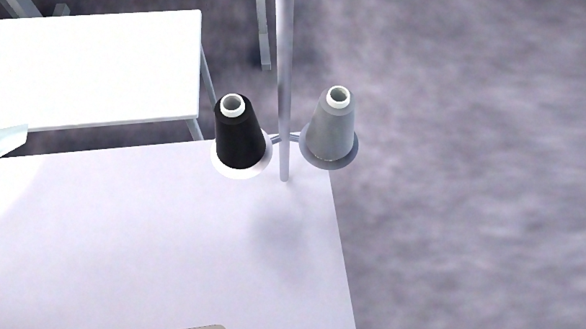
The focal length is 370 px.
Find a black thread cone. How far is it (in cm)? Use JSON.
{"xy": [239, 145], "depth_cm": 43.8}
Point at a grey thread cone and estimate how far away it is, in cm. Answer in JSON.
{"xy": [326, 132], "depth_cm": 44.9}
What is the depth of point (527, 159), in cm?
155.3
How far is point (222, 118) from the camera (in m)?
0.409
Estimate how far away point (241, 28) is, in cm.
188.0
